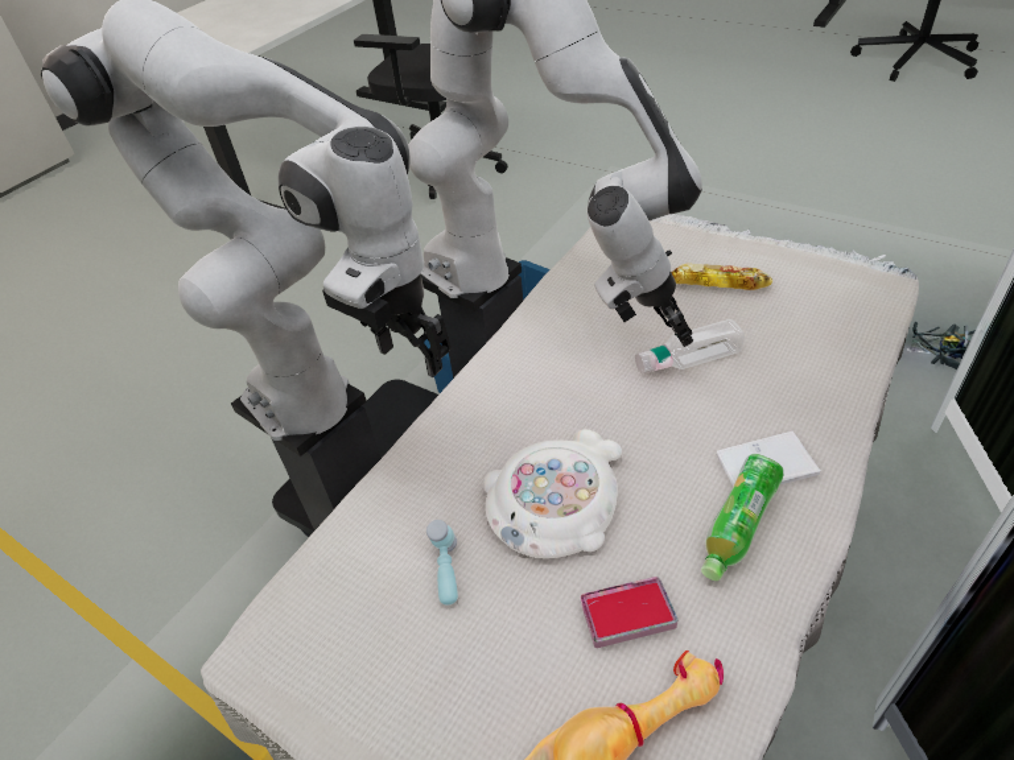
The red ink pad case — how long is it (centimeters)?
Roughly 12.6cm.
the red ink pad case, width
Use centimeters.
Roughly 7.8cm.
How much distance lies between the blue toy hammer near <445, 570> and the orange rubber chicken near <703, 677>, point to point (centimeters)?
Roughly 39.6cm.
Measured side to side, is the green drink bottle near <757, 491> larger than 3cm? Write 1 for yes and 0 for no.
1
